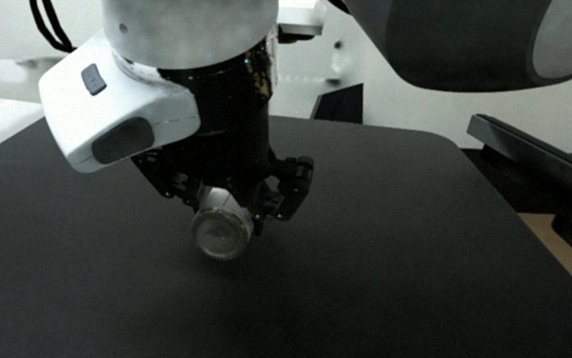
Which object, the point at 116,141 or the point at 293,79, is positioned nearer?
the point at 116,141

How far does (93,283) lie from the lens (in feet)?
1.09

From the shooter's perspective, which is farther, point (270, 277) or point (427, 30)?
point (270, 277)

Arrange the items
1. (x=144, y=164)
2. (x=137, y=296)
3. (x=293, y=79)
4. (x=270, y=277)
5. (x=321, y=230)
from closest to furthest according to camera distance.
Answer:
(x=144, y=164) → (x=137, y=296) → (x=270, y=277) → (x=321, y=230) → (x=293, y=79)

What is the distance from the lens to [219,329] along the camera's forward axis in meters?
0.31

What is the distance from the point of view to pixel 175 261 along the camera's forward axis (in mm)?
369

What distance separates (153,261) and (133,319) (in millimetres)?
67

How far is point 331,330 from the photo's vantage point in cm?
32.9

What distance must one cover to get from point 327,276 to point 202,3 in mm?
288

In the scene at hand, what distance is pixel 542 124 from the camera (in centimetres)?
184.5

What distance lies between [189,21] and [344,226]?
0.34 metres

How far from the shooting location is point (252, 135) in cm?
23.9

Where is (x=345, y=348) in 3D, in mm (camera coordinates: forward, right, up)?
(317, 41, -125)

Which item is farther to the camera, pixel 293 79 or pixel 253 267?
pixel 293 79

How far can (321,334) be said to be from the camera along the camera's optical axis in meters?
0.32

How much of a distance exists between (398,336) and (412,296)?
52 millimetres

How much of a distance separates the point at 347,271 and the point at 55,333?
9.86 inches

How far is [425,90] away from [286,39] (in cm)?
154.0

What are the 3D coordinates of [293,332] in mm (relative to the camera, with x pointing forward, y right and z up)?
(322, 3, -117)

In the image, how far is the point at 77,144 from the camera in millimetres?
174

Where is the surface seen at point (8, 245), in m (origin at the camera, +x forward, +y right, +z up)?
(0.353, -0.262, -0.063)

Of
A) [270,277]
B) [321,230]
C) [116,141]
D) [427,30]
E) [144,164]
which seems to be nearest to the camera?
[427,30]

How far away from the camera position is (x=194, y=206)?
0.35m
